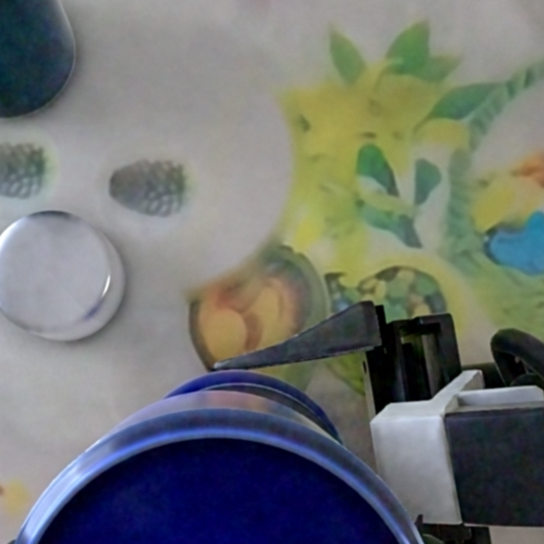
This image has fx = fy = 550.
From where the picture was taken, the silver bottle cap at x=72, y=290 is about 27 cm away.
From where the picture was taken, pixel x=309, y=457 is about 7 cm away.
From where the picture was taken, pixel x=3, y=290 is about 27 cm away.
